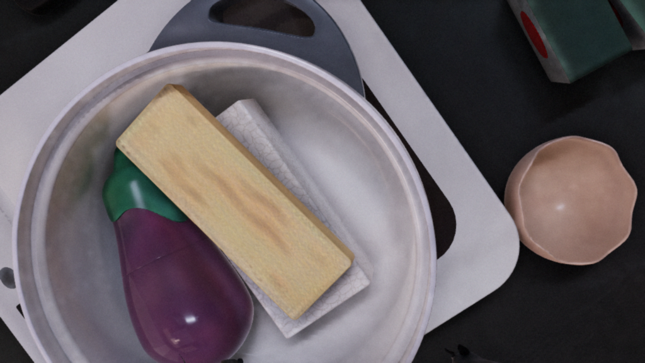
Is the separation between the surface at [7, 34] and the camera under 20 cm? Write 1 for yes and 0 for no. 0
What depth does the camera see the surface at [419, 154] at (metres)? It's about 0.245 m away.
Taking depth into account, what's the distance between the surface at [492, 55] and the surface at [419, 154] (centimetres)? About 5.3 cm, straight-line.
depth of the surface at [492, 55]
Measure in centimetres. Around 27.0 cm.
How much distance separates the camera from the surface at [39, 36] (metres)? Estimated at 0.290 m.
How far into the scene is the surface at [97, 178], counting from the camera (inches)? It's about 9.5 in away.
